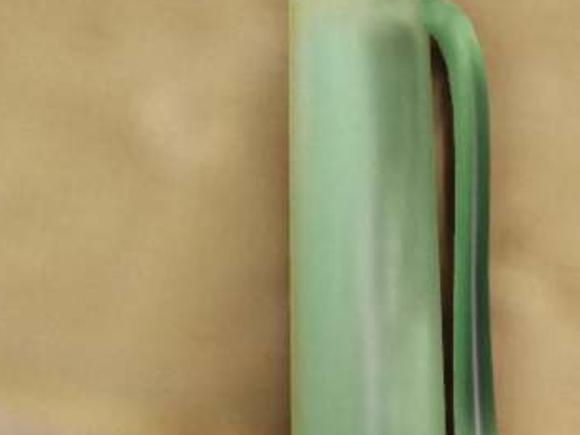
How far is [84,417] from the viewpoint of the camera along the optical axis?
0.137m

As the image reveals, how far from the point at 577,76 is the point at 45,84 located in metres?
0.055

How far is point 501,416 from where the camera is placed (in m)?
0.135

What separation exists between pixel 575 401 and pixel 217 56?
51 mm

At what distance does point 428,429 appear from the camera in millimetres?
124

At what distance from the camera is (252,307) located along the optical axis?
13.9 cm

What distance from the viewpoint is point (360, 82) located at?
13.0 cm

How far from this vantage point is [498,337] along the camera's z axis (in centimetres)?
13.7

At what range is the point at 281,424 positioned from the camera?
136mm

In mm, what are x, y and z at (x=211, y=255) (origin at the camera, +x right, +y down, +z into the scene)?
(-8, 4, 141)

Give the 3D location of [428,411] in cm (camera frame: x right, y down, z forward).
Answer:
(1.2, 1.7, 12.4)

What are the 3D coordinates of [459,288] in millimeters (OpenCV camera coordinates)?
(15, 6, 128)

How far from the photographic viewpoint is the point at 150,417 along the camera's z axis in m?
0.136

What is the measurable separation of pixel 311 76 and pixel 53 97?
0.098 feet

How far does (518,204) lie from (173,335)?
3.7 cm

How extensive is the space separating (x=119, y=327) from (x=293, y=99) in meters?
0.029

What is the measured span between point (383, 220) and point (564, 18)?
0.035 metres

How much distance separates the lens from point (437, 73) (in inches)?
5.71
